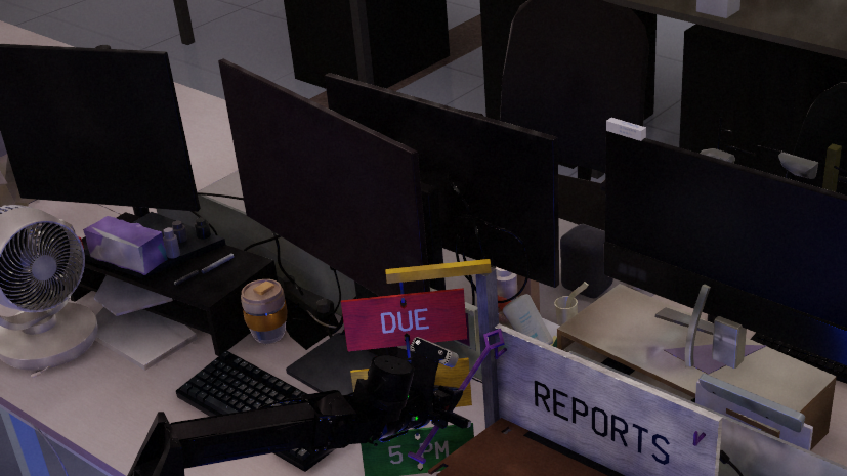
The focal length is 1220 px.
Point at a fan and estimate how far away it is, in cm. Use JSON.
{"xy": [55, 318], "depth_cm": 253.1}
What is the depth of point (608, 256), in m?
2.268
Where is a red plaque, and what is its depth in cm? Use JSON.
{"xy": [383, 314], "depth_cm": 192.4}
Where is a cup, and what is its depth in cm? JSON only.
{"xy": [263, 302], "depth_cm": 244.3}
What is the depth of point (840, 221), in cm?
193.9
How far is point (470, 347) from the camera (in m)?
2.358
